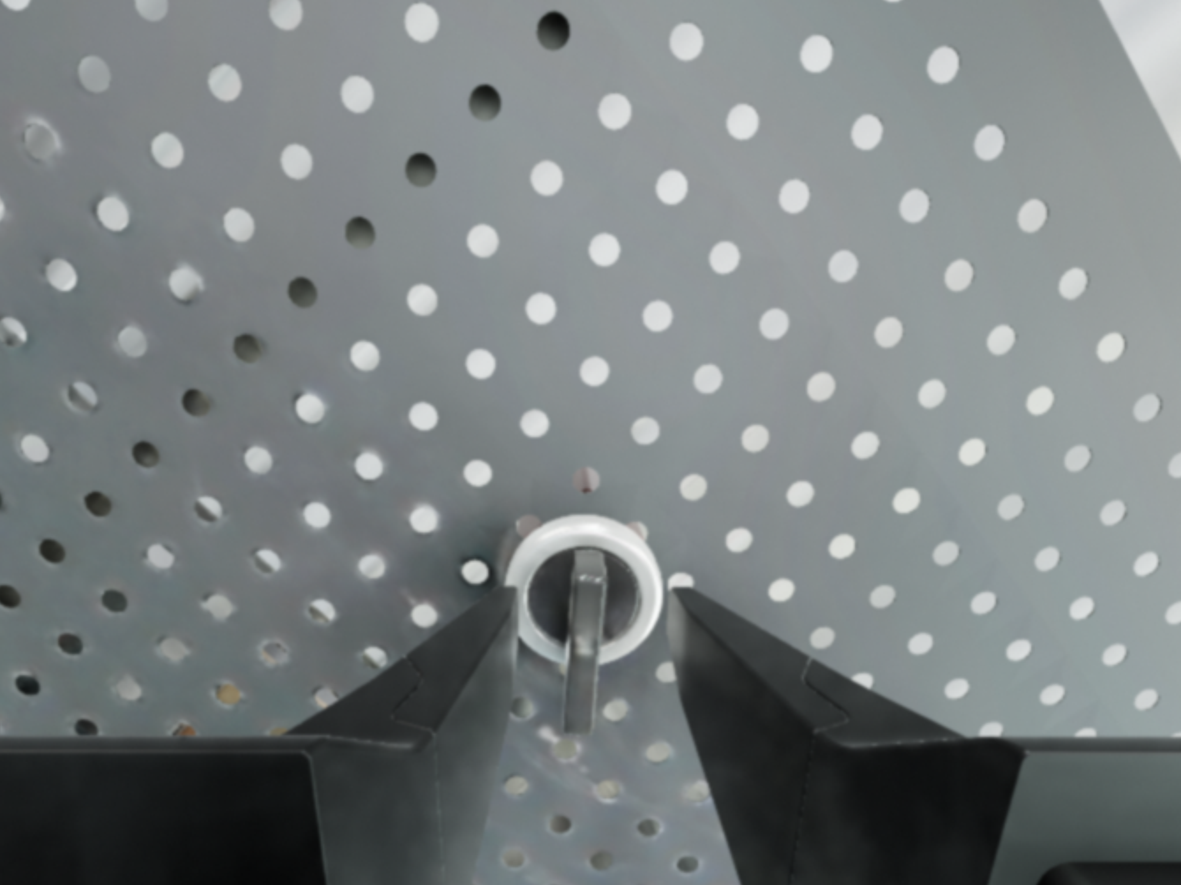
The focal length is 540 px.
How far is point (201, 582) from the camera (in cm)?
11.7
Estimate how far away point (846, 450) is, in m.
0.110
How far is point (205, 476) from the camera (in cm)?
11.1
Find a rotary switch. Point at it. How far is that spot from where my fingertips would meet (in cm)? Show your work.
Where the fingertips would meet: pixel (594, 616), depth ≈ 10.9 cm
Rotary switch: pixel (589, 614), depth ≈ 9.9 cm
Ahead = object depth - fingertip depth = 9.9 - 10.9 = -1.0 cm
Right of the fingertips ≈ -0.1 cm
Down from the fingertips ≈ -0.2 cm
Distance = sqrt(ahead^2 + right^2 + down^2) = sqrt((-1.0)^2 + (-0.1)^2 + (-0.2)^2) = 1.0 cm
